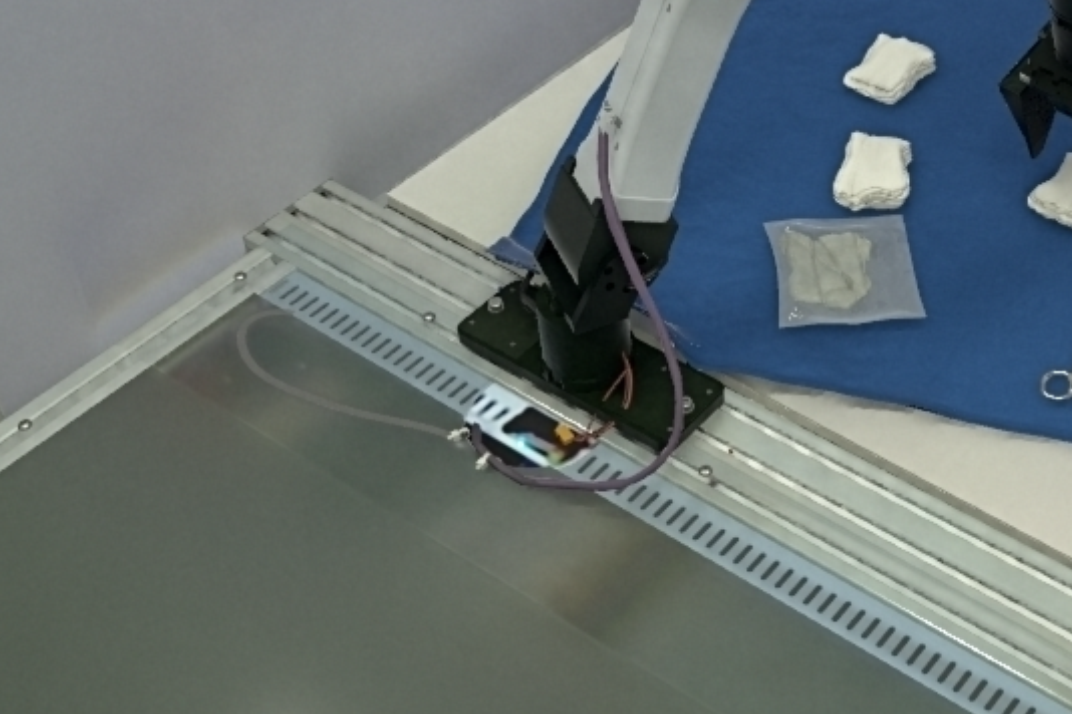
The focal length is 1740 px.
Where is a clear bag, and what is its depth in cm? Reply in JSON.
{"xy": [836, 267], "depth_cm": 130.5}
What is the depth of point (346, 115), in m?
1.40
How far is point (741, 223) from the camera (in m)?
1.36
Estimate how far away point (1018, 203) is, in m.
1.38
